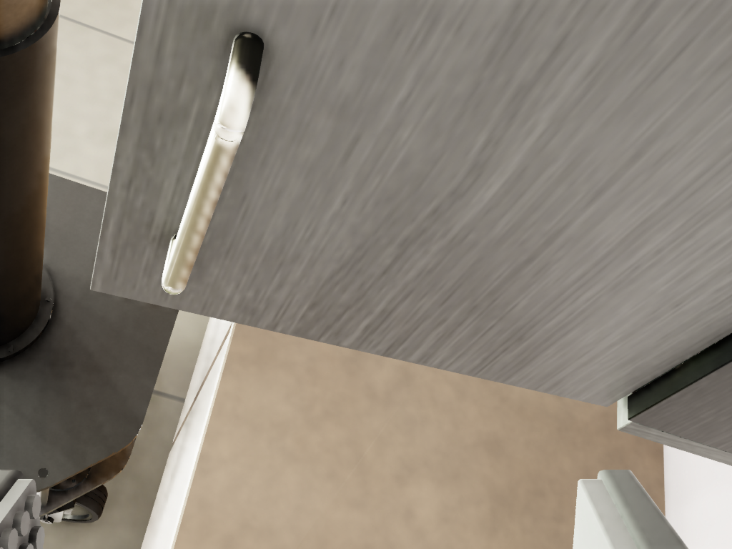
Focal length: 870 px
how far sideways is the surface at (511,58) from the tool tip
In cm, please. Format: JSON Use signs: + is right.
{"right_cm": 5.4}
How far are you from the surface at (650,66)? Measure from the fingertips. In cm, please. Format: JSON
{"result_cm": 20.1}
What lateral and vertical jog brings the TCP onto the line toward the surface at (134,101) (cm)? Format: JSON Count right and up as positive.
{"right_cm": -7.5, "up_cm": 4.3}
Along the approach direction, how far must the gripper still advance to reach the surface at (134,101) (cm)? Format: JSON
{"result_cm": 19.7}
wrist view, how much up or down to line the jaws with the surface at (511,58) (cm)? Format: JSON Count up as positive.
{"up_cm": 5.8}
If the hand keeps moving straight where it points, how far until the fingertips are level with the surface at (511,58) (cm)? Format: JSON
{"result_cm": 16.9}
